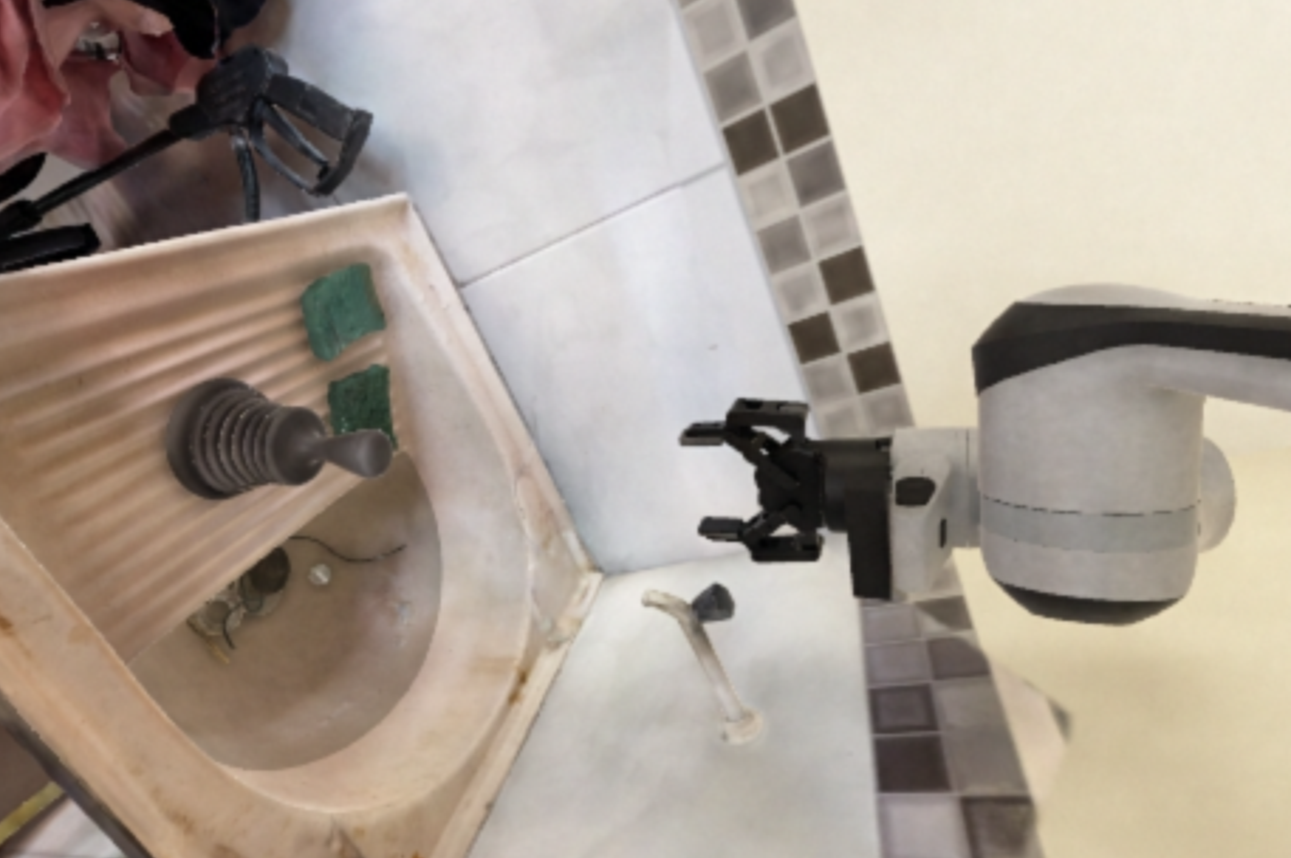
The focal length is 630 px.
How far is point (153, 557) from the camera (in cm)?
51.7
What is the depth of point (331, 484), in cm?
70.6
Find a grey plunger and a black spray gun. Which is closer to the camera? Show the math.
Grey plunger: pixel (289, 450), depth ≈ 52.0 cm
Black spray gun: pixel (250, 105), depth ≈ 68.3 cm
Depths: 52.0 < 68.3
Closer to the camera: grey plunger
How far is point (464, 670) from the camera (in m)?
0.764
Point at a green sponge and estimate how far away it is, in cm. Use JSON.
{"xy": [348, 292], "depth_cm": 67.5}
